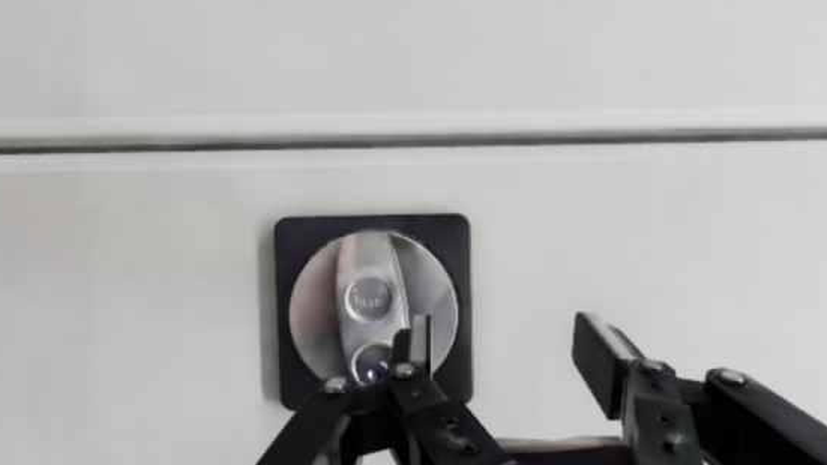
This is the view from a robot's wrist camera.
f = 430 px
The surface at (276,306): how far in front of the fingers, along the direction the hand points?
21 millimetres
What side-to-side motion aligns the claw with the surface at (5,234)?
Left: 215 millimetres
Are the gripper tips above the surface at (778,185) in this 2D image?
Nope
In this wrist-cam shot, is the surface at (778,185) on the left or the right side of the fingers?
Right
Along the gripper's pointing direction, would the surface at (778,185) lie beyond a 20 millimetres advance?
Yep
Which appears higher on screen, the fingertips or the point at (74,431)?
The fingertips
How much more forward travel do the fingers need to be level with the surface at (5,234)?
29 millimetres
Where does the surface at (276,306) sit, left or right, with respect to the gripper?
Left
